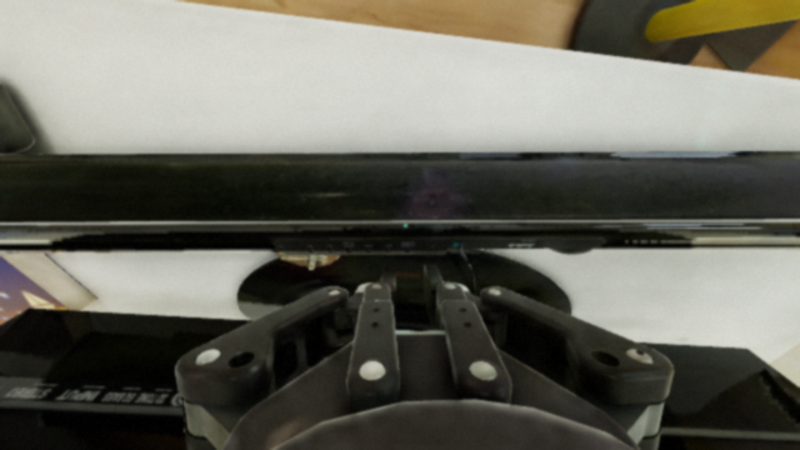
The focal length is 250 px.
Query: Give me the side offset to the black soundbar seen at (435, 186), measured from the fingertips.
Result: I'd say 1.7 centimetres right.
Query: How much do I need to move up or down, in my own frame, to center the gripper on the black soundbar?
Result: It's 5.8 centimetres up.
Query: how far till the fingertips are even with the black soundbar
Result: 1.6 centimetres ahead.
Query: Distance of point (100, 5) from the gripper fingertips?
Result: Point (100, 5) is 27.3 centimetres away.
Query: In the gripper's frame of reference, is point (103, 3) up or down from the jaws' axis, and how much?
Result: Estimate: 17.8 centimetres up.
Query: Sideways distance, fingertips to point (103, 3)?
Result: From here, 20.4 centimetres left.
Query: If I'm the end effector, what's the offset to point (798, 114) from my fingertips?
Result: Move the gripper 31.3 centimetres right, 11.5 centimetres up and 5.9 centimetres forward.
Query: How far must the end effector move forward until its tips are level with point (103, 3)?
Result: 3.5 centimetres.
